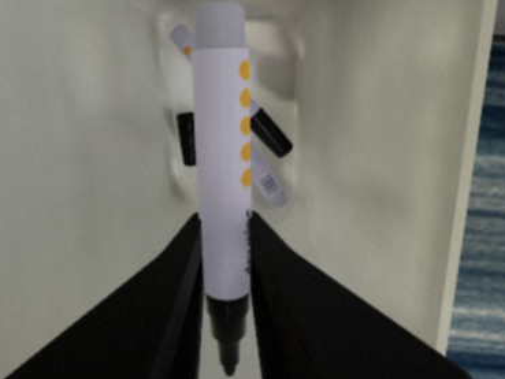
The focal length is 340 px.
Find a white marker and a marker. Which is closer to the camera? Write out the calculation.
White marker: at (219, 56), depth ≈ 8.9 cm
Marker: at (278, 194), depth ≈ 27.4 cm
Comparison: 8.9 < 27.4
Closer to the camera: white marker
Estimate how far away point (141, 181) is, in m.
0.221
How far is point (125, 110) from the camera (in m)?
0.202
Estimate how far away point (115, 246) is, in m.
0.192
